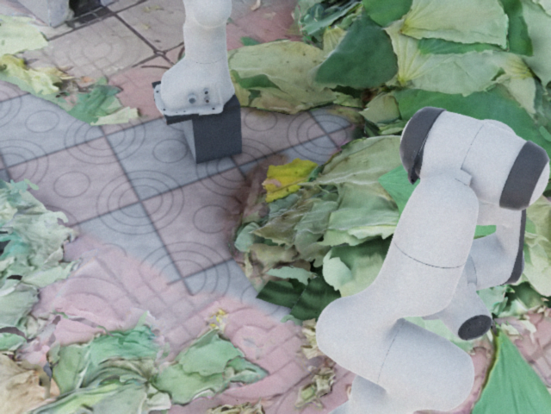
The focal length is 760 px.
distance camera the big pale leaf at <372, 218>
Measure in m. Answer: It's about 1.86 meters away.
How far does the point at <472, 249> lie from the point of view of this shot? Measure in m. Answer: I'd estimate 1.43 meters.
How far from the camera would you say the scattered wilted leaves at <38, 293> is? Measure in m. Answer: Somewhere near 1.89 meters.
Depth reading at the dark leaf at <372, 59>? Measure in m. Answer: It's about 2.30 meters away.
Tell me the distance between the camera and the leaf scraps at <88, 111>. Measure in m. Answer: Roughly 2.37 meters from the viewpoint.
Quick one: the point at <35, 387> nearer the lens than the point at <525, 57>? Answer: Yes
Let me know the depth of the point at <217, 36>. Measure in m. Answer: About 1.94 meters.
